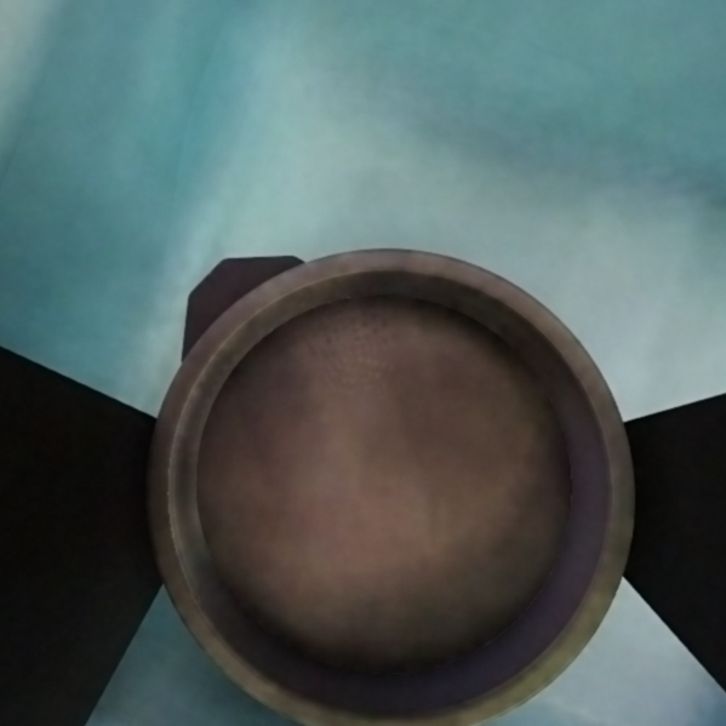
point <659, 244> approach depth from the gripper tips = 5.3 cm.
L/R of point <659, 244> w.r.t. gripper = Right.
vertical error from the tool axis to point <659, 244>, wrist view = 4.0 cm up.
